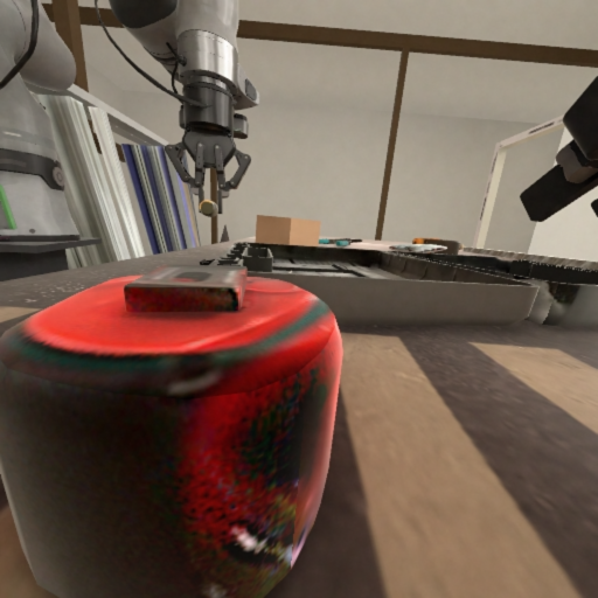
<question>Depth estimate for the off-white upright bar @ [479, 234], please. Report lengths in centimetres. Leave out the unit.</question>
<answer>131.7</answer>
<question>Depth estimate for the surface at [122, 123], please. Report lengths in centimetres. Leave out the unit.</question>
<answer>116.5</answer>
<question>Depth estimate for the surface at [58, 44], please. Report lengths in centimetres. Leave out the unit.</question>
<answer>49.4</answer>
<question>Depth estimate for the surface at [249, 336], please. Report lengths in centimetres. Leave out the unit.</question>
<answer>4.3</answer>
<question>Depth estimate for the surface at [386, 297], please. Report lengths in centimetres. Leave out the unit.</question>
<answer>16.2</answer>
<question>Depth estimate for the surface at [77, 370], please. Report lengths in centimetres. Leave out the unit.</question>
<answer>3.3</answer>
